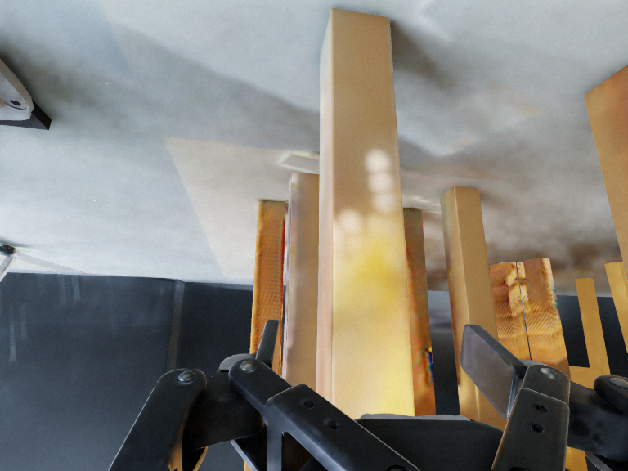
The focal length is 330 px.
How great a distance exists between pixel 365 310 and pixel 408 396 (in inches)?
1.83

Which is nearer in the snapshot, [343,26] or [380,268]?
[380,268]

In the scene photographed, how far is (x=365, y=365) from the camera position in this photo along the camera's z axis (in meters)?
0.162

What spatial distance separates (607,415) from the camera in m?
0.099

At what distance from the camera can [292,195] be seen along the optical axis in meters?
0.449

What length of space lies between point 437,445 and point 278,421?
4.0 centimetres

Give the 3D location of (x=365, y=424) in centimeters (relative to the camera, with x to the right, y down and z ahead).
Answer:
(1.4, 5.0, 8.5)

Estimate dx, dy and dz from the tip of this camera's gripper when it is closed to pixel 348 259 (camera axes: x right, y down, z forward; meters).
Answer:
(-0.008, -0.034, 0.008)

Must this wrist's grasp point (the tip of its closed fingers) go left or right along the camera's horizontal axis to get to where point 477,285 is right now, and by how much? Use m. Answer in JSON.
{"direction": "right", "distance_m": 0.205}

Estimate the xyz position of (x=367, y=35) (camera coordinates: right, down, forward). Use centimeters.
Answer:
(3.6, -13.4, 21.9)

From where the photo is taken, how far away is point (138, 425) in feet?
0.263

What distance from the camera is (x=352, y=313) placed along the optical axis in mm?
167

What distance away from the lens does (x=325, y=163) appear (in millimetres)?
208

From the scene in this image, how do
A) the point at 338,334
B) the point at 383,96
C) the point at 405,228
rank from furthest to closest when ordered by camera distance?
the point at 405,228
the point at 383,96
the point at 338,334

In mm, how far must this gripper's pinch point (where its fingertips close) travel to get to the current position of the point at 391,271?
33

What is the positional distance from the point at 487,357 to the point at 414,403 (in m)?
0.442

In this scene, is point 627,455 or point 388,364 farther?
point 388,364

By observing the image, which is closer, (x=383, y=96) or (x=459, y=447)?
(x=459, y=447)

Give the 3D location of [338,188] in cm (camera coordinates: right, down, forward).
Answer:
(1.4, -2.7, 18.4)

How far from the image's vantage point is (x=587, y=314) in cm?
135.9

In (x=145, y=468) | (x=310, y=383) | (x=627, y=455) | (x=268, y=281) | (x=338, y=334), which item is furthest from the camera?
(x=268, y=281)

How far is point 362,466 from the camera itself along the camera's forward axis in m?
0.066

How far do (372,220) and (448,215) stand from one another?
37.2cm

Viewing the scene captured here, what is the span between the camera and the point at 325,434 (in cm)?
7.3

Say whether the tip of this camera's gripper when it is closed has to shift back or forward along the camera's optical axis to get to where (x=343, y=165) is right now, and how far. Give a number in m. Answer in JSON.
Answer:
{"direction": "forward", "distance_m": 0.023}

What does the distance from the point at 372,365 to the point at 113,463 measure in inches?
4.67

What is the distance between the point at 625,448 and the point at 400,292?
96 mm
